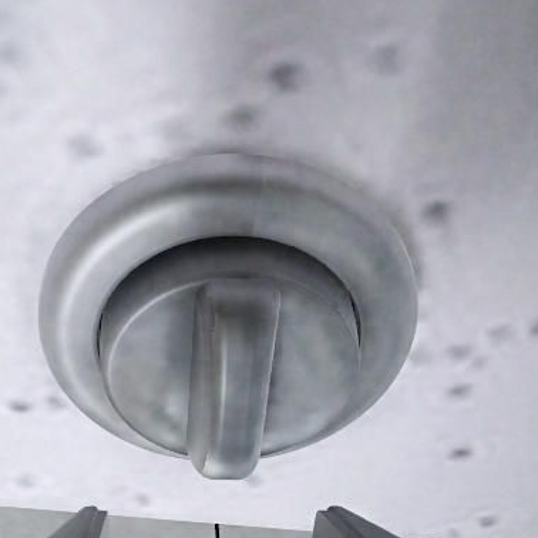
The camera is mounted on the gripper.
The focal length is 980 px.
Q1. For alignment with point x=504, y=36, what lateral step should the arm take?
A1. The off-center distance of point x=504, y=36 from the gripper centerline is 0.04 m to the right.

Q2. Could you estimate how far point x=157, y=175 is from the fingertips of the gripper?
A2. The separation between the fingertips and point x=157, y=175 measures 0.05 m.

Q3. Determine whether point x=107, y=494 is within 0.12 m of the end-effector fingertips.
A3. yes

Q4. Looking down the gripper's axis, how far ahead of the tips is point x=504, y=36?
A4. The approach depth from the fingertips to point x=504, y=36 is about 0.04 m.

